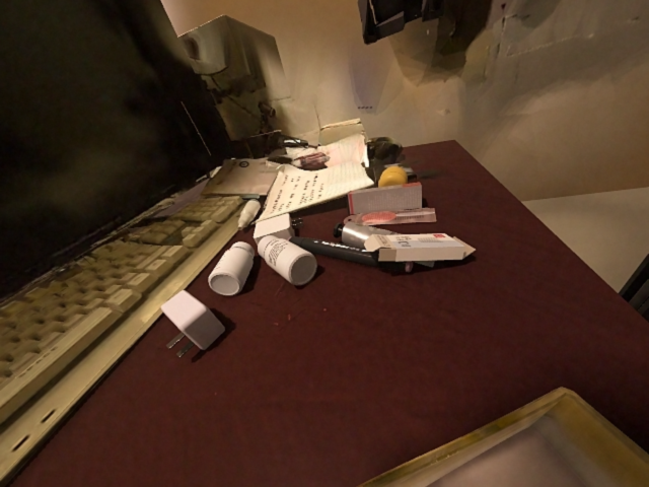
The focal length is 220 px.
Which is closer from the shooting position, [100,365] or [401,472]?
[401,472]

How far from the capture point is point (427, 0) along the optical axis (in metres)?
0.324

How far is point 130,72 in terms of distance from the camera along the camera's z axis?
35.0 centimetres

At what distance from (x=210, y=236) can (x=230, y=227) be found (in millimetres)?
34

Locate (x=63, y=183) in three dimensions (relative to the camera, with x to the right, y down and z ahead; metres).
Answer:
(-0.324, -0.075, 0.271)

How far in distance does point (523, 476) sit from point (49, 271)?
441 mm

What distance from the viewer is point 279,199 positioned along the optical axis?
16.30 inches

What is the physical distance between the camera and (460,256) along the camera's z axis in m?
0.183

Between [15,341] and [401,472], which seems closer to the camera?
[401,472]

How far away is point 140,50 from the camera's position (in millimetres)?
367

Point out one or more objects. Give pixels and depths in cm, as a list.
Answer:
- white lined notebook [295, 186]: 42.5 cm
- flat paper booklet [236, 176]: 47.7 cm
- white pill bottle [228, 266]: 22.1 cm

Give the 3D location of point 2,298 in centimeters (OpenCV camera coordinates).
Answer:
(-33.1, 5.7, 22.5)

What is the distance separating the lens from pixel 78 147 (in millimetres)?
286

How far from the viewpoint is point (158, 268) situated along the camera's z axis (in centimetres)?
26.2

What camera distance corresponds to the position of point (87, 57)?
30.1cm

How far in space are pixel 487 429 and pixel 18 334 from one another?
0.376 metres

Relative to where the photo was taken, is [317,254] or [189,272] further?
[189,272]

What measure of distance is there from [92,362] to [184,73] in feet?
1.708
